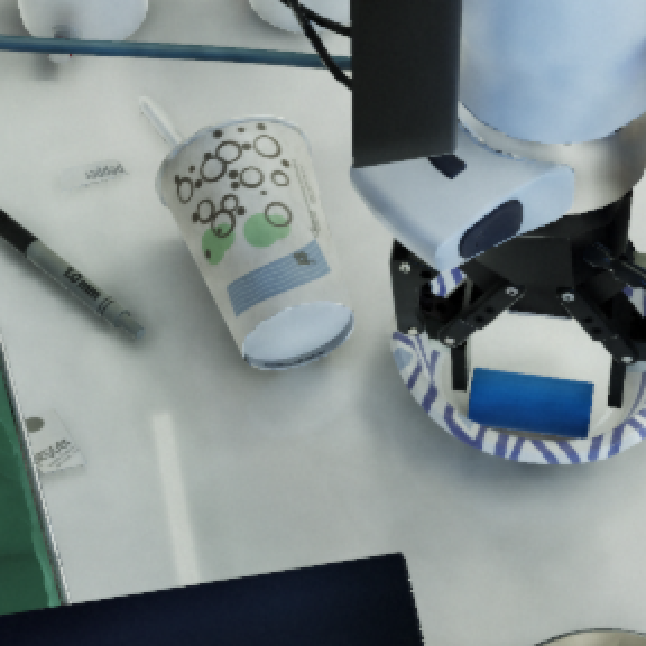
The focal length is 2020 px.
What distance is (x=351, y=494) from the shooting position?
1010mm

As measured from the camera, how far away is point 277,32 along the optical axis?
3.991ft

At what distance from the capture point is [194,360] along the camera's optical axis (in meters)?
1.064

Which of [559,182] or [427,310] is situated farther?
[427,310]

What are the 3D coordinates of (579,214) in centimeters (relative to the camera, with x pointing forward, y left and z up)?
(86.2, -11.0, 4.7)

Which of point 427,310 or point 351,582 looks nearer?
point 351,582

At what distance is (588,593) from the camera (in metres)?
0.973

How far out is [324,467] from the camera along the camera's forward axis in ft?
3.347

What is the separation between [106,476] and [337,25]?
0.256 m

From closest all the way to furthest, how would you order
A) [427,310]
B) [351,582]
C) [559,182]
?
1. [351,582]
2. [559,182]
3. [427,310]

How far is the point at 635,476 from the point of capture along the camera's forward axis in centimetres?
101.3

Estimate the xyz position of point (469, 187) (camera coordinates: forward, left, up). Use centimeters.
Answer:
(82.5, -6.0, 5.6)

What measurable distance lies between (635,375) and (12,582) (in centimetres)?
33.3

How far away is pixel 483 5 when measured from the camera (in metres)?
0.773

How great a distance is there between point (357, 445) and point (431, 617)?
0.345ft

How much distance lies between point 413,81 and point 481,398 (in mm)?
688

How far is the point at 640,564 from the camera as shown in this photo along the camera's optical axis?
98.2cm
